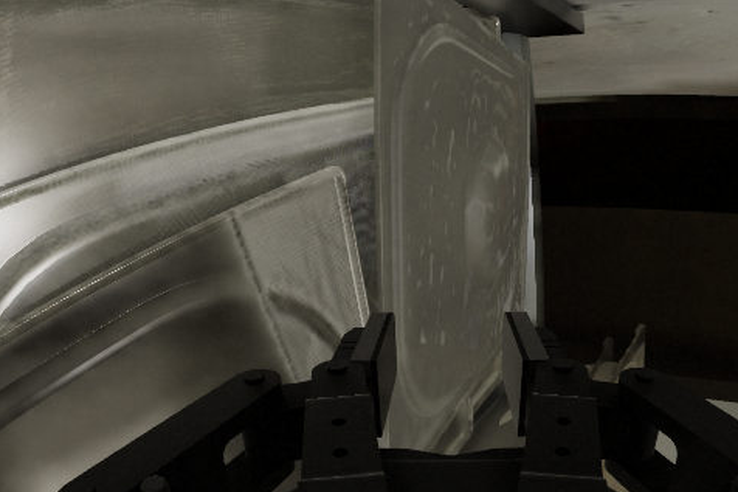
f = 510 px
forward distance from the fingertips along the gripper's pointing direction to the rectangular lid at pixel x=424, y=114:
11 cm
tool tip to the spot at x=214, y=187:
9 cm
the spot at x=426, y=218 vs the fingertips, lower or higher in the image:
higher
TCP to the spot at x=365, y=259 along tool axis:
9 cm
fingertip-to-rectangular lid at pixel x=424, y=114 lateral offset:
1 cm to the left
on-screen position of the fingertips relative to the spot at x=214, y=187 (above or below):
below
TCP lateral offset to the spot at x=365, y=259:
4 cm to the left
